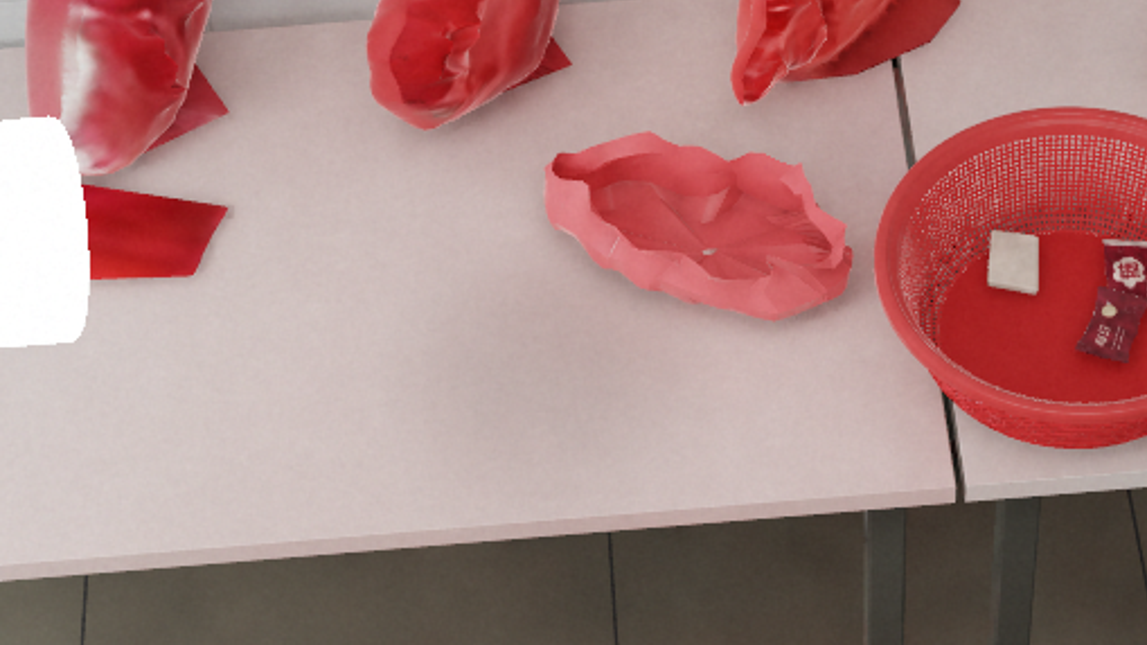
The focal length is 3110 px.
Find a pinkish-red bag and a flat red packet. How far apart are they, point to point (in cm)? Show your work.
Pinkish-red bag: at (620, 213), depth ~ 287.1 cm
Flat red packet: at (143, 219), depth ~ 287.5 cm
Difference across the image ~ 44.2 cm
Depth difference = 287.5 - 287.1 = 0.4 cm
Distance = sqrt(difference across the image**2 + depth difference**2) = sqrt(44.2**2 + 0.4**2) = 44.2 cm
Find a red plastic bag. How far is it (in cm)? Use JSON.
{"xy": [821, 5], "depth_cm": 291.1}
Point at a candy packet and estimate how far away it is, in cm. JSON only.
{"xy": [1130, 274], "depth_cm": 278.2}
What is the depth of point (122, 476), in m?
2.703
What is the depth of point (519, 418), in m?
2.728
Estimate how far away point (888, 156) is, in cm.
290.4
